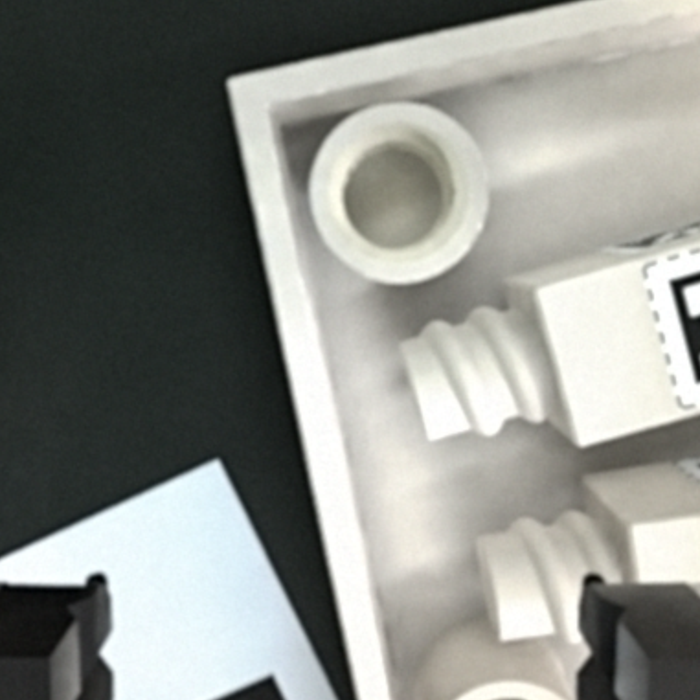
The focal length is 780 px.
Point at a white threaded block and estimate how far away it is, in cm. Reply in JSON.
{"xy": [662, 337], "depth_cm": 13.7}
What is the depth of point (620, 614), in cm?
7.1
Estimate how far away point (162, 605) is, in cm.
18.2
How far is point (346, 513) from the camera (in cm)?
14.7
